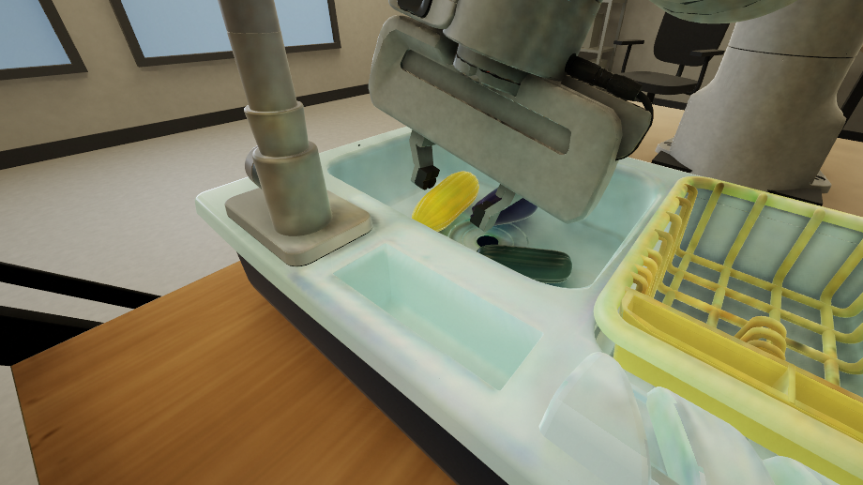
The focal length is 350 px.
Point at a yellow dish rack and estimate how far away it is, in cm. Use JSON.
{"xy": [689, 352], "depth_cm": 12.6}
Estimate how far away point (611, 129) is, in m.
0.20
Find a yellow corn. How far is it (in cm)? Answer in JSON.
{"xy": [440, 204], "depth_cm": 27.9}
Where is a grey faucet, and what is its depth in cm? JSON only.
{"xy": [344, 222], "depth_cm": 18.7}
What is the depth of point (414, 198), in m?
0.34
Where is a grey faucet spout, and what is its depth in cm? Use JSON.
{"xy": [248, 3], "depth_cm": 12.8}
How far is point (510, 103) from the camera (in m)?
0.23
